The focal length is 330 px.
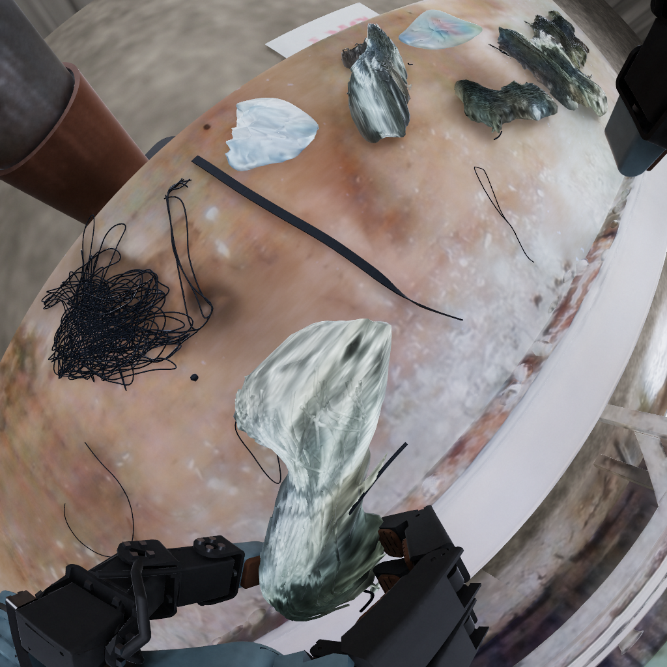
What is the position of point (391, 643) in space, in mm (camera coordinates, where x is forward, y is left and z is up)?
(57, -15, -79)

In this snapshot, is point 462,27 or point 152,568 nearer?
point 152,568

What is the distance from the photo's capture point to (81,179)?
0.940 ft

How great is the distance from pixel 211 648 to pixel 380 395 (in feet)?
0.41

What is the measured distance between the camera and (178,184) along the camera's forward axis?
28.1 centimetres

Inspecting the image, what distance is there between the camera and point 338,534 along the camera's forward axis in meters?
0.13

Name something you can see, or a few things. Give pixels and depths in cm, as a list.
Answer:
- black strip (292, 219): 29.5 cm
- blue white scrap (269, 133): 27.9 cm

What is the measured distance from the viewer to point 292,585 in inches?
4.71

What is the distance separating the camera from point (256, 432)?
12.1 centimetres

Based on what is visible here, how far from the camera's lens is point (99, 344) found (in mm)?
269

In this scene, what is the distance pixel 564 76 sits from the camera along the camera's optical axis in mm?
296

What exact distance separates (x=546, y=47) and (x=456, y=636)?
2.164 feet

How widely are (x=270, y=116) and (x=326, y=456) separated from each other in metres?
0.31

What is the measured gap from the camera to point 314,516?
127 millimetres

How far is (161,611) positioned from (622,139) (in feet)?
0.85

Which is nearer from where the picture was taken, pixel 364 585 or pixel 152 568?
pixel 152 568

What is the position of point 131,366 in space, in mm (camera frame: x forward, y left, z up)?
(273, 194, -32)

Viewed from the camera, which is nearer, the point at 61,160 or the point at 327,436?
the point at 327,436
